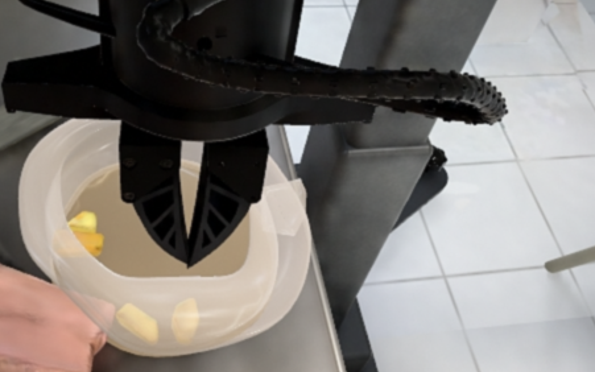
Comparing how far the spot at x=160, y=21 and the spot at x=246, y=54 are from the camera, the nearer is the spot at x=160, y=21.
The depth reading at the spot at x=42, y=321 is 13.1 inches.
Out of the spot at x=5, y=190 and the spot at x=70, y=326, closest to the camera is the spot at x=70, y=326.
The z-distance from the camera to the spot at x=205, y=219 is 12.2 inches.
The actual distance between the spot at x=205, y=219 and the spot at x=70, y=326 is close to 3.8 inches.
